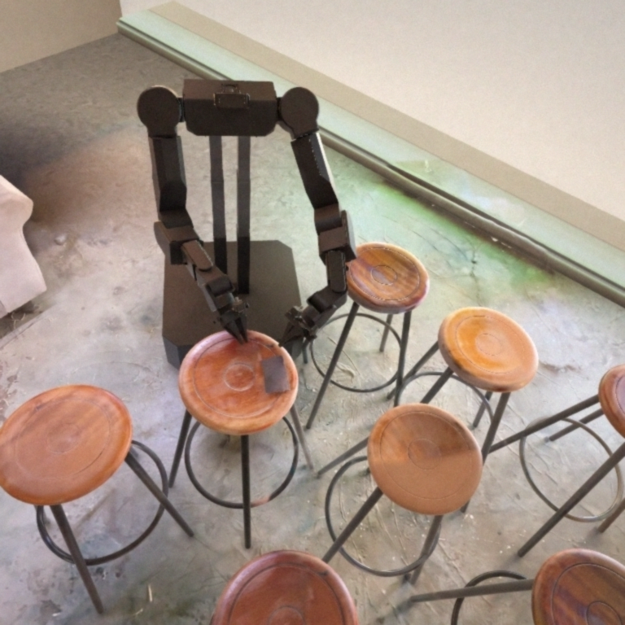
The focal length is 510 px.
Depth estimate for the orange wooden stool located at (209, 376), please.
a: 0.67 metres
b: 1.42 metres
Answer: b
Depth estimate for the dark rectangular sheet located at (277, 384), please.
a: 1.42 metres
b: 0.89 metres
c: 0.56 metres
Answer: a
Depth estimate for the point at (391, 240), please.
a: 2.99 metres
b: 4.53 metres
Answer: a
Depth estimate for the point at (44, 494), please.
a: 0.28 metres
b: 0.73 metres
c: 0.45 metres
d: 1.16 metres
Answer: d
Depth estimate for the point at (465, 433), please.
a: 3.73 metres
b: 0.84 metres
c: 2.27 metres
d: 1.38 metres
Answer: d
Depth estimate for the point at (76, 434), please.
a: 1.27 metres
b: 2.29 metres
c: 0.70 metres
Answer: a
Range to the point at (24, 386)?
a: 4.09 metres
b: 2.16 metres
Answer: b
